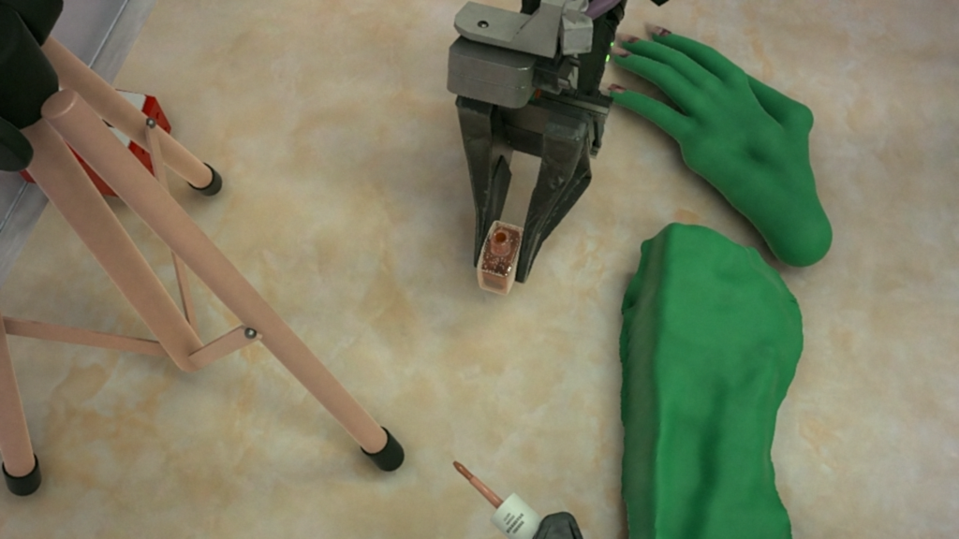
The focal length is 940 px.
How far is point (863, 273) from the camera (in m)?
0.62
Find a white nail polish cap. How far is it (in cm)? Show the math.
Position in the image: (523, 517)
Opposite edges: (453, 462), (533, 536)
Span in pixels = √((533 − 453)² + (536 − 462)²) = 109 px
Physical span ≈ 4.5 cm
Distance from the camera = focal length × physical span ÷ span in pixels = 940 × 4.5 ÷ 109 = 38.8 cm
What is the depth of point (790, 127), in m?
0.63
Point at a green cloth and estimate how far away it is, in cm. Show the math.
Position in the image: (690, 424)
Opposite edges: (623, 380), (792, 380)
Span in pixels = 792 − 623 = 169 px
Physical span ≈ 9.9 cm
Distance from the camera = focal length × physical span ÷ span in pixels = 940 × 9.9 ÷ 169 = 55.1 cm
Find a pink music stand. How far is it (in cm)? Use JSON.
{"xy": [77, 121], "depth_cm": 33.4}
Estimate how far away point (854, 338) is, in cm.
59.8
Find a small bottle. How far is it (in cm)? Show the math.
Position in the image: (494, 259)
Opposite edges: (491, 290), (508, 223)
Span in pixels = √((508 − 491)² + (290 − 223)²) = 69 px
Physical span ≈ 4.3 cm
Distance from the camera = focal length × physical span ÷ span in pixels = 940 × 4.3 ÷ 69 = 58.6 cm
